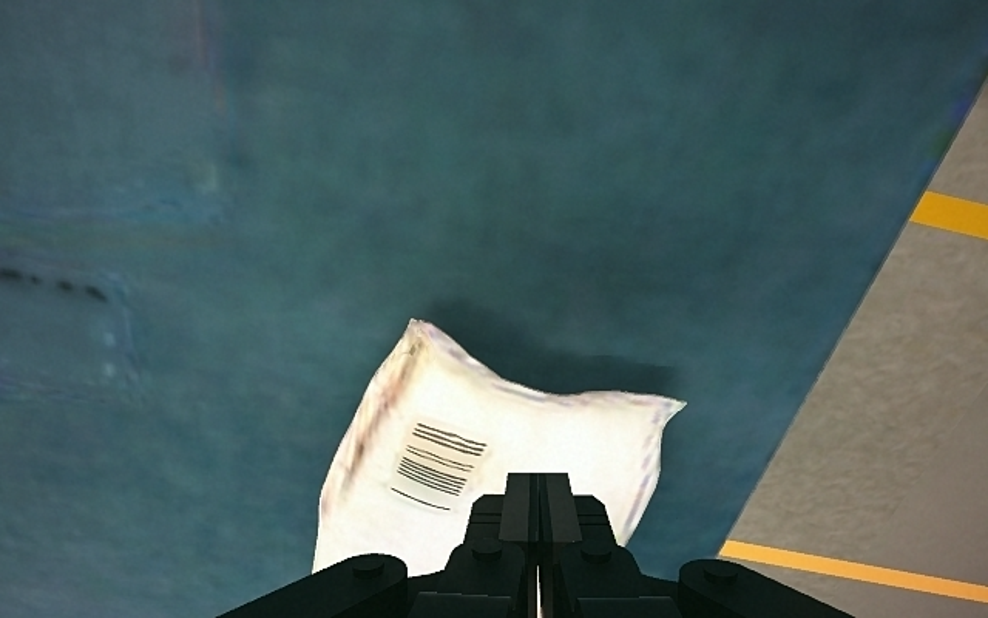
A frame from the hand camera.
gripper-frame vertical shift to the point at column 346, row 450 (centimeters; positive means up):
-1.0
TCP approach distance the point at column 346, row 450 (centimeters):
8.0
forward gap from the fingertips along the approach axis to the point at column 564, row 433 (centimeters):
6.8
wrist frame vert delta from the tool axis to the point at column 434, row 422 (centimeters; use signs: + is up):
0.5
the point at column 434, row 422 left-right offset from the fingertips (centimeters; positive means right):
-3.1
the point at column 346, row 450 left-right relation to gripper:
left
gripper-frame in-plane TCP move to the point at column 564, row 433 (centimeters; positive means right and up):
(0.9, 0.0)
